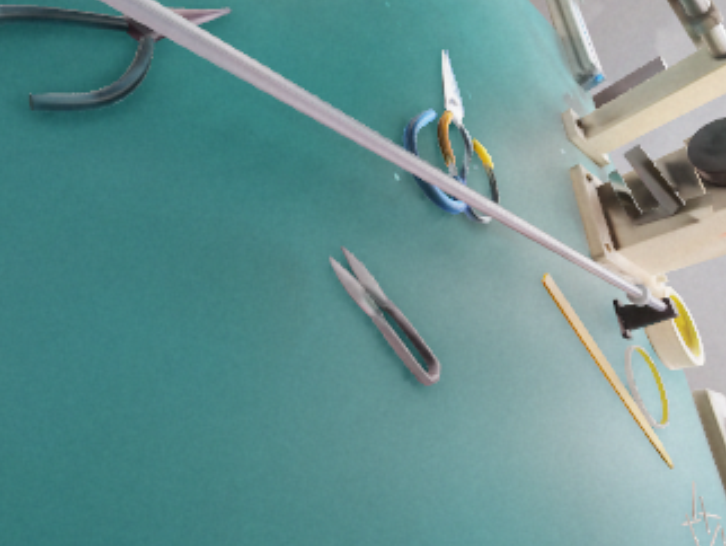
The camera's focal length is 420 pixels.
Checking: how far is the dark handled pliers near (129, 80) from the spot at (693, 156)? Roughly is fine.
Answer:
49 centimeters
depth of the dark handled pliers near (129, 80)
Roughly is fine.
Answer:
18 centimeters
For the thread snips near (361, 296) and the scissors near (449, 95), which is farther from the camera?
Answer:
the scissors
camera to the flat yellow stick near (573, 319) distance pls
Roughly is fine.
Answer:
38 centimeters
